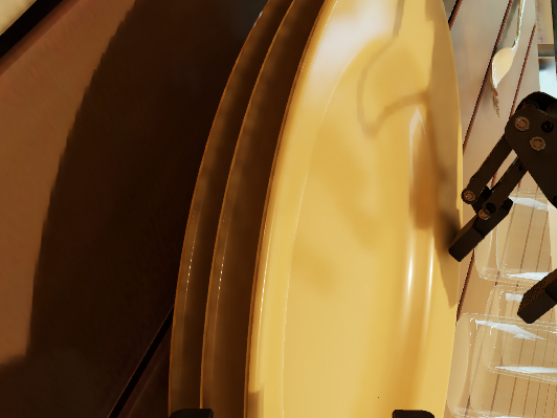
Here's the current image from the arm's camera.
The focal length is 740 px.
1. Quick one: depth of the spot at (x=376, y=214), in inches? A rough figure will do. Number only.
11
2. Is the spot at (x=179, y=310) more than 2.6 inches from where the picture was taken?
yes
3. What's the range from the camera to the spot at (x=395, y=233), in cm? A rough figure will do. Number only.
31
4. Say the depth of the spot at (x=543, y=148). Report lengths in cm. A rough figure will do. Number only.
29
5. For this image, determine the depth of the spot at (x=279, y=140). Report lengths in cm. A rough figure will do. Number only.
15
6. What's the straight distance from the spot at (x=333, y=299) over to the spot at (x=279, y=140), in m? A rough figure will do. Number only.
0.10
